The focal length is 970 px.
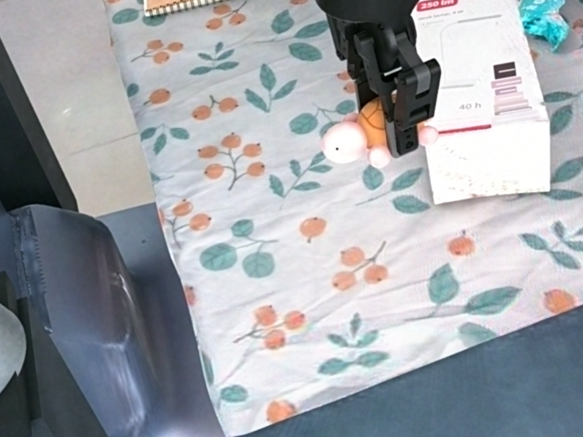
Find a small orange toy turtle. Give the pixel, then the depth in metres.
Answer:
(353, 127), 0.702 metres

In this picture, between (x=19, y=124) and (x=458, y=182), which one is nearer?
(x=458, y=182)

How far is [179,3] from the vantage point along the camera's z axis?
3.795 feet

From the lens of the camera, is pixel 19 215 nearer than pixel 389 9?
No

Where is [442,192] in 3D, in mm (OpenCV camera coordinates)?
(134, -23, 863)

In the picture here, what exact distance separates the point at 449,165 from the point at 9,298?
0.408 meters

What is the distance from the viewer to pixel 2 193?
124.8 centimetres

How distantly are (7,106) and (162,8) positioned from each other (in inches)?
8.81

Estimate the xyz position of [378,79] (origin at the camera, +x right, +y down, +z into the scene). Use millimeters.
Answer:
(58, -93, 650)

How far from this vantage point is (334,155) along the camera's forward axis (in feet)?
2.302

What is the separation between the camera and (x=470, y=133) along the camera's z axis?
81.2cm

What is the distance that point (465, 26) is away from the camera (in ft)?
2.970

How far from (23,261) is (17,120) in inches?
7.78

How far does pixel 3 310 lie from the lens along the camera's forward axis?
2.663 ft

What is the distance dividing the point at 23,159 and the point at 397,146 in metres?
0.676

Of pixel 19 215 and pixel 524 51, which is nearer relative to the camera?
pixel 524 51

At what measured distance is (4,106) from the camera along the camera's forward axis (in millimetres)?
1162

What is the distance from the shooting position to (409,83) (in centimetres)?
60.7
